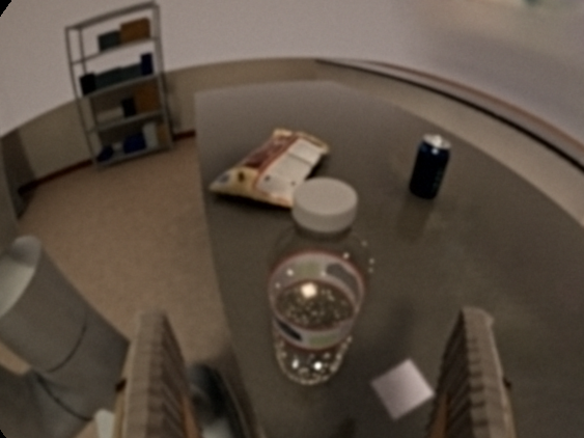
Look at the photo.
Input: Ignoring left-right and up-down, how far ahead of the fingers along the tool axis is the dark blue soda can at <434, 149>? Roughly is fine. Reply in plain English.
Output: To be level with the dark blue soda can, the gripper must still advance 0.34 metres.
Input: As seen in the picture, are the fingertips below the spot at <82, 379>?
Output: No.
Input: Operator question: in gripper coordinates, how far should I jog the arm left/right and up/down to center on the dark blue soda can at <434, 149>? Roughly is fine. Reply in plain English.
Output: Aligning the claw with the dark blue soda can at <434, 149> in gripper coordinates takes 0.22 metres right and 0.06 metres up.
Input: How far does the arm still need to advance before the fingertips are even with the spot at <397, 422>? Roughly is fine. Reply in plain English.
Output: The remaining forward travel before the fingers are even with the spot at <397, 422> is 0.01 metres.
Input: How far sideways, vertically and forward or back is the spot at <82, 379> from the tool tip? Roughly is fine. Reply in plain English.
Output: In the tool frame, the spot at <82, 379> is offset from the fingertips by 0.30 metres left, 0.18 metres down and 0.01 metres forward.
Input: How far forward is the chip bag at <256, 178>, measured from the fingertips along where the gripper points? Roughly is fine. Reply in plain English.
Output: Looking down the gripper's axis, the fingertips are behind the chip bag by 0.34 metres.
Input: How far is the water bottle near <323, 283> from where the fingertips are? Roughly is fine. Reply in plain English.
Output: From the end effector fingertips to the water bottle near <323, 283> it is 0.02 metres.
